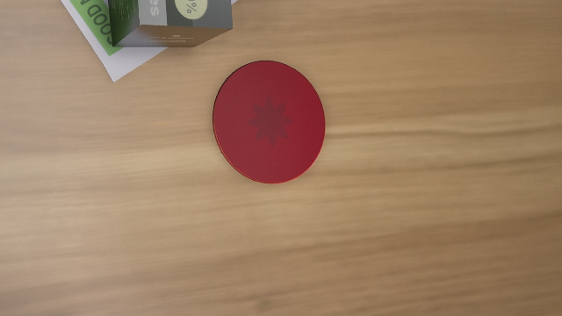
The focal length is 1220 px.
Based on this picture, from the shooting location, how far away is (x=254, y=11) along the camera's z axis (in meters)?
0.896

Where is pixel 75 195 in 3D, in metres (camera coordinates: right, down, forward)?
(-0.139, 0.025, 0.822)

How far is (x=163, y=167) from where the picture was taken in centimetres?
85.2

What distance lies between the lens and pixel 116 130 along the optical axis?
0.840m

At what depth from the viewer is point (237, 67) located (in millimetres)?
885

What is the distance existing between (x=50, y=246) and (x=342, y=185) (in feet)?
0.745

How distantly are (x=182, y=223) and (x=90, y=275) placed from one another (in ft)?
0.246

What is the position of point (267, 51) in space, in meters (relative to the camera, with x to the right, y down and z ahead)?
(-0.010, -0.078, 0.898)

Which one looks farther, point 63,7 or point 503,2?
point 503,2

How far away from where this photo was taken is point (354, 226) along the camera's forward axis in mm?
915

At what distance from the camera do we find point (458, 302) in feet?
3.112

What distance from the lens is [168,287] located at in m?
0.844

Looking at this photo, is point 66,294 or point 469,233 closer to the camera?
point 66,294

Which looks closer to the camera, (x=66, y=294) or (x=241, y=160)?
(x=66, y=294)

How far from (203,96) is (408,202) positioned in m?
0.185

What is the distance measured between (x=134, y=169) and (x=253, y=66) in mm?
119

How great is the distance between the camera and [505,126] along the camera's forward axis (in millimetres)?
986
